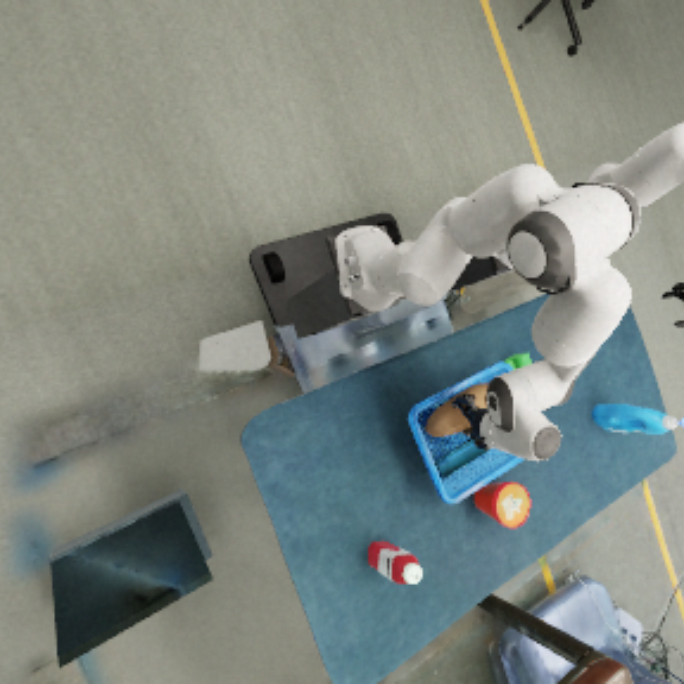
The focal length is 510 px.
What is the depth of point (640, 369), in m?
1.78
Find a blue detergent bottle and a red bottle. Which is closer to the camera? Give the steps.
Blue detergent bottle: pixel (618, 423), depth ≈ 157.7 cm
Red bottle: pixel (393, 559), depth ≈ 113.7 cm
Compare the depths: 113.7 < 157.7
Closer to the camera: red bottle
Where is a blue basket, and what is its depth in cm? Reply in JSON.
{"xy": [473, 478], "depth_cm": 131.7}
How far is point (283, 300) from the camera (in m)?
1.90
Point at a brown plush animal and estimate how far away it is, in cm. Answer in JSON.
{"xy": [447, 416], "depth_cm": 126.4}
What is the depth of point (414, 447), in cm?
133.9
